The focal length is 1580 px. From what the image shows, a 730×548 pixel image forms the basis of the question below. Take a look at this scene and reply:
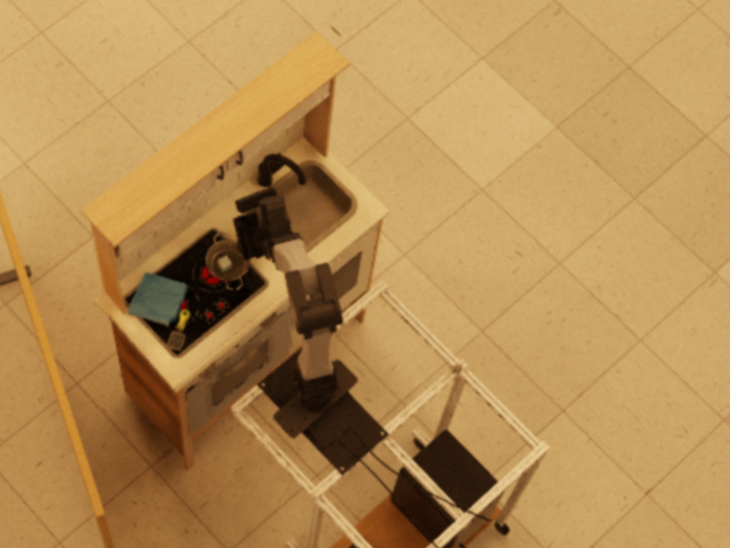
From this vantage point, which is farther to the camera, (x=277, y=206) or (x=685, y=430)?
(x=685, y=430)

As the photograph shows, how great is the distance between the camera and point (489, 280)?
4.382 meters

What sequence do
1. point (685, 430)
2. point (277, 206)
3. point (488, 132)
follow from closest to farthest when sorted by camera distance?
point (277, 206), point (685, 430), point (488, 132)

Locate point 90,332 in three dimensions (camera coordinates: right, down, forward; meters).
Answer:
(-0.740, 0.158, 4.234)

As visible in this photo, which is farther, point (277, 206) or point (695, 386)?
point (695, 386)

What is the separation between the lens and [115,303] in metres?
3.529

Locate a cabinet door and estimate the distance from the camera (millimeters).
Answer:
(346, 267), 3787 millimeters

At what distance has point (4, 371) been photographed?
164.26 inches

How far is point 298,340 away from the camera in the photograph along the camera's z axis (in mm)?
3955

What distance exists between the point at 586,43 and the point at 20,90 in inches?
65.40

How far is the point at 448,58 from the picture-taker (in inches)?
183.58

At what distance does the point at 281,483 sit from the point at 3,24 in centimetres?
160.6

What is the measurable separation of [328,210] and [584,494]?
41.71 inches

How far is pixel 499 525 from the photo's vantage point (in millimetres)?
4049

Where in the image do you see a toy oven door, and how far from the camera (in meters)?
(219, 389), 3.761 meters

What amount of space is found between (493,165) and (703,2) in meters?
0.867

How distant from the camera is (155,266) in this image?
3.587 m

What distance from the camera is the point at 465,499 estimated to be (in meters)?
3.760

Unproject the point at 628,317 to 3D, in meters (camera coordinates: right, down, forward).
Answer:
(0.720, 0.118, 4.367)

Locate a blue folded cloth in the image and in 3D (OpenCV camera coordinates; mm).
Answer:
[163,301], at (-452, 62, 3539)
